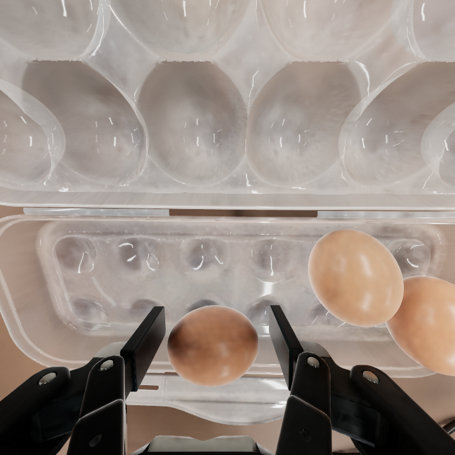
range to the spot at pixel (167,415) from gripper tips	14.2 centimeters
fingers closest to the spot at pixel (205,429) or the spot at pixel (138,430)	the spot at pixel (205,429)
